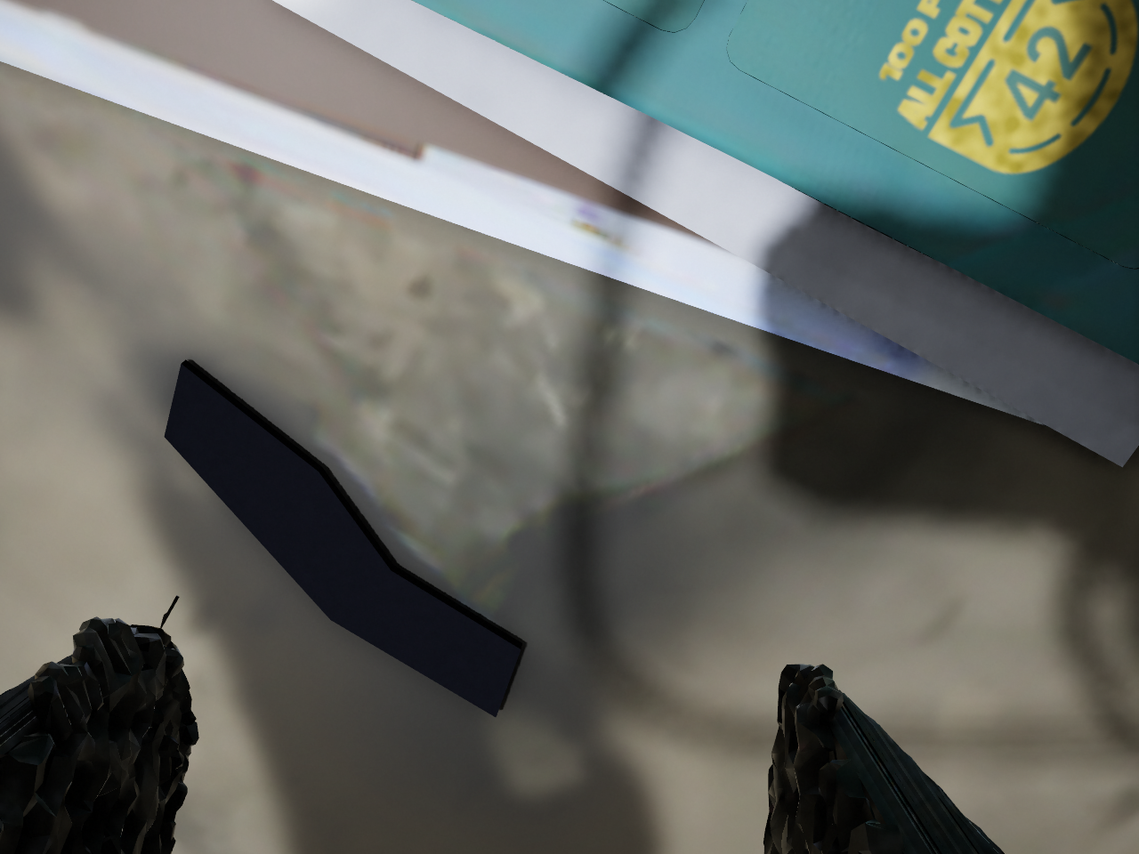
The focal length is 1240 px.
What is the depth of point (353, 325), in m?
0.267
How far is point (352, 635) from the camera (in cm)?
29.5
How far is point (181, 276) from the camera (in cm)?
26.6
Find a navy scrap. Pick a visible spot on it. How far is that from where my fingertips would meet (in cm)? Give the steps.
Where the fingertips would meet: at (475, 714), depth ≈ 9.7 cm
Navy scrap: at (238, 449), depth ≈ 27.6 cm
Forward = object depth − fingertip depth = 27.6 − 9.7 = 17.9 cm
Right of the fingertips ≈ -6.6 cm
Down from the fingertips ≈ -1.7 cm
Distance = √(forward² + right² + down²) = √(17.9² + (-6.6)² + (-1.7)²) = 19.2 cm
